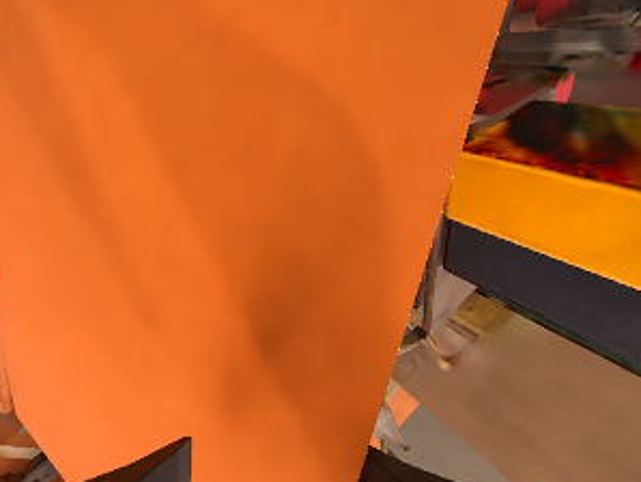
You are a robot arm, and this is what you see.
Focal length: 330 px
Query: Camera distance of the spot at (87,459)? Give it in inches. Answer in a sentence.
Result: In this image, the depth of the spot at (87,459) is roughly 7.4 inches.
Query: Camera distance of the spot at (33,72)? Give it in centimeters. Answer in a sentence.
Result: In this image, the depth of the spot at (33,72) is roughly 10.3 centimeters.
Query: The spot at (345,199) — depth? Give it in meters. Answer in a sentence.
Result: The camera is separated from the spot at (345,199) by 0.073 meters.
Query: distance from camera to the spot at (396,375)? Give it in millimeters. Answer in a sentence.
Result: The spot at (396,375) sits 730 millimeters from the camera.
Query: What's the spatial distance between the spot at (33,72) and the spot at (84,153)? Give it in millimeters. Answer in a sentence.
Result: distance from the spot at (33,72) to the spot at (84,153) is roughly 42 millimeters
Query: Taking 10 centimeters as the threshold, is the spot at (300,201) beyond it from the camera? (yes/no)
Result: No.
